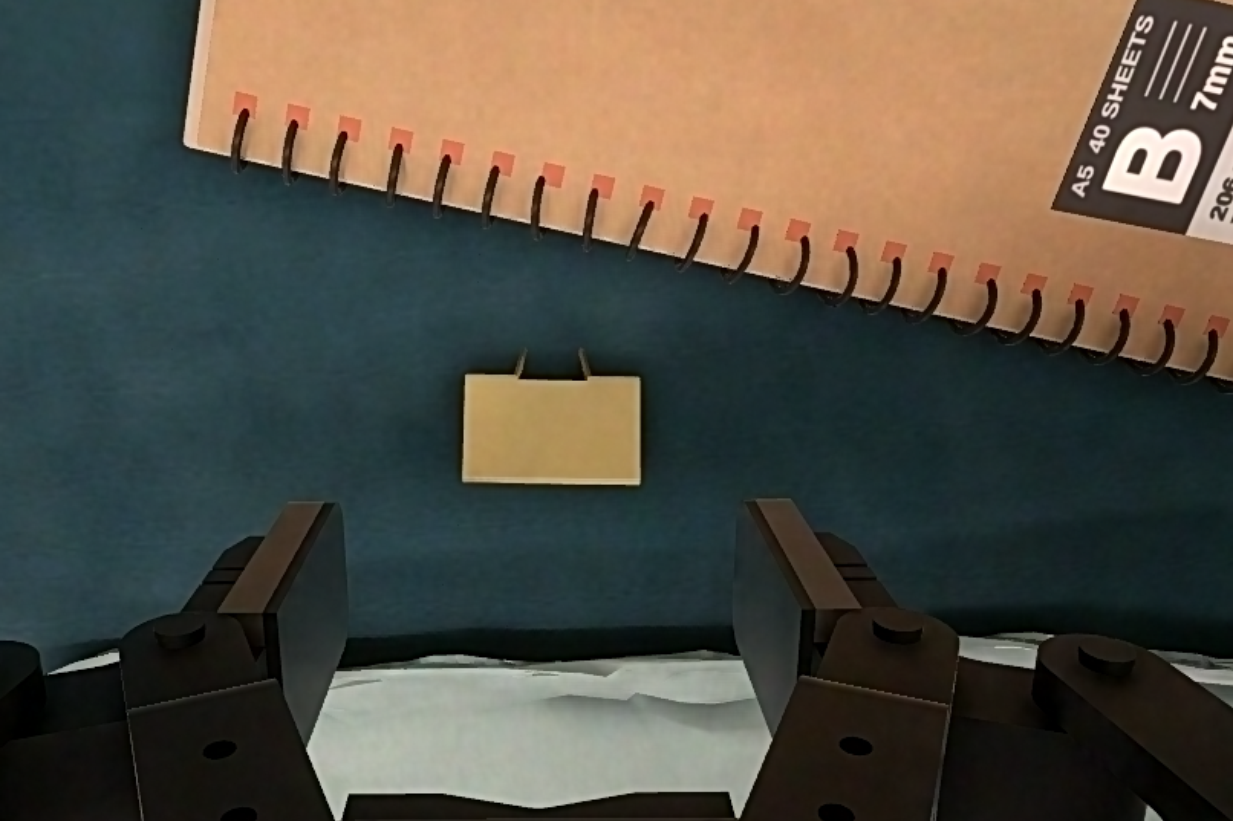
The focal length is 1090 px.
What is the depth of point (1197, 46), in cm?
17.4
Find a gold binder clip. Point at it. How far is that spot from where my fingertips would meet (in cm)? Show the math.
Where the fingertips would meet: pixel (540, 571), depth ≈ 15.4 cm
Gold binder clip: pixel (572, 442), depth ≈ 19.8 cm
Forward = object depth - fingertip depth = 19.8 - 15.4 = 4.4 cm
Right of the fingertips ≈ 0.6 cm
Down from the fingertips ≈ -1.7 cm
Distance = √(forward² + right² + down²) = √(4.4² + 0.6² + (-1.7)²) = 4.8 cm
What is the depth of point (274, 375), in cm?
20.3
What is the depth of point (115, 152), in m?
0.188
